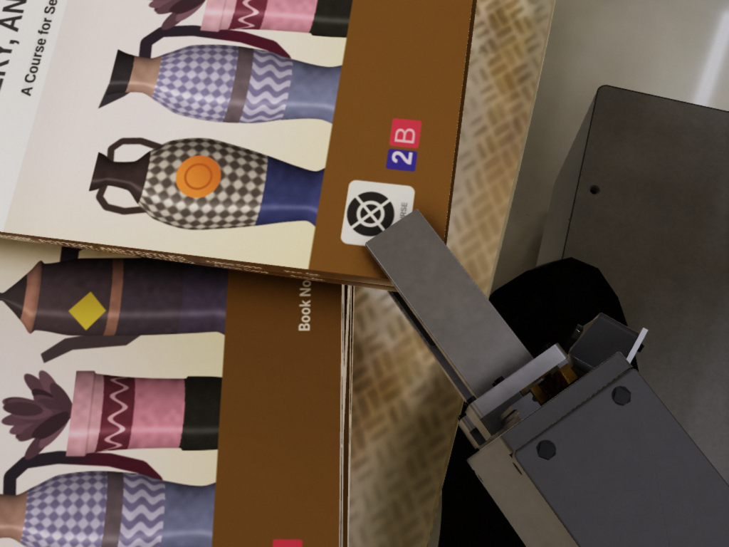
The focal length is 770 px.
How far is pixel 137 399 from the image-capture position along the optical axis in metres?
0.338

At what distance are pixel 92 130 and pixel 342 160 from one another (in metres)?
0.110

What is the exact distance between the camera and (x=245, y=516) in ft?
1.052

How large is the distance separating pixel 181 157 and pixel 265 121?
0.038 m

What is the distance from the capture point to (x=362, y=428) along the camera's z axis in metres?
0.419

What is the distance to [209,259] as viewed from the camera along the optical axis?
31.4cm

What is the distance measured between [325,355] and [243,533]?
3.19 inches

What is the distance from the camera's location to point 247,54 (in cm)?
33.8

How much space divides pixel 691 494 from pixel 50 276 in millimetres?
284

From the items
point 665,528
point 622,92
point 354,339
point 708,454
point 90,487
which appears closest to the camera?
point 665,528

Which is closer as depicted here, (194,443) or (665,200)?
(194,443)

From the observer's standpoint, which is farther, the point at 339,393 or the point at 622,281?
the point at 622,281

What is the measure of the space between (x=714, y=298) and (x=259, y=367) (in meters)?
0.687

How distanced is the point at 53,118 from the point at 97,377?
115 millimetres

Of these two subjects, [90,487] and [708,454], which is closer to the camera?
[90,487]

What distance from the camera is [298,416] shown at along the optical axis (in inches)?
13.12

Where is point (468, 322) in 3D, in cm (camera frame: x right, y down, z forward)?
(3.9, 1.8, 28.9)

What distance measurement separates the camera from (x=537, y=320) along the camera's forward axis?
1.845 feet

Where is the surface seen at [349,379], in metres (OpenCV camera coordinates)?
(-0.008, 0.054, 0.391)

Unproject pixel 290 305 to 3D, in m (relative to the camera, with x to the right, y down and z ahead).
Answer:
(-0.033, 0.015, 0.350)

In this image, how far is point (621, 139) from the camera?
937 mm

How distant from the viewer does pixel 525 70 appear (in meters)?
0.488

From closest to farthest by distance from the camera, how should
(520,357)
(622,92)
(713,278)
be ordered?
1. (520,357)
2. (713,278)
3. (622,92)
